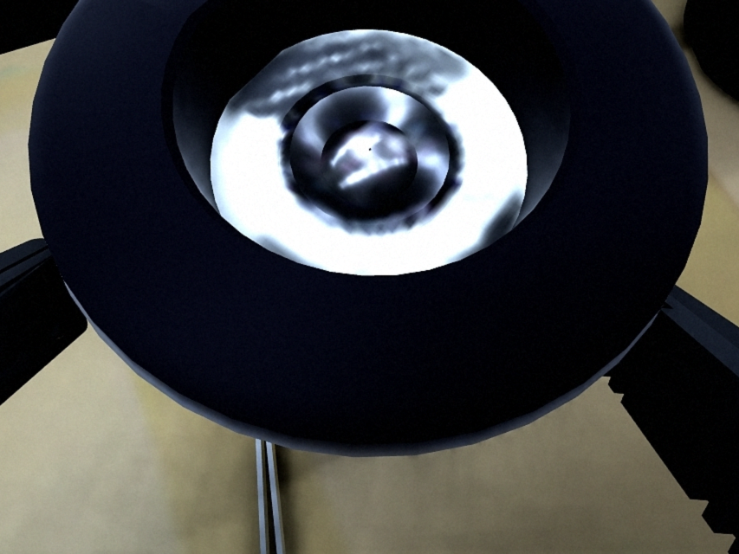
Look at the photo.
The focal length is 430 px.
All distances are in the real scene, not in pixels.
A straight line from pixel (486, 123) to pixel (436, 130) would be 0.008 m long.
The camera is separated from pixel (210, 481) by 0.136 m.
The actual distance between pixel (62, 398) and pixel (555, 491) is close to 0.163 m.
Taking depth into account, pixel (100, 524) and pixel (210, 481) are 0.034 m apart.
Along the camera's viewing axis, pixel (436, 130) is 0.071 m out.
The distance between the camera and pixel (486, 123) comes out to 0.072 m.
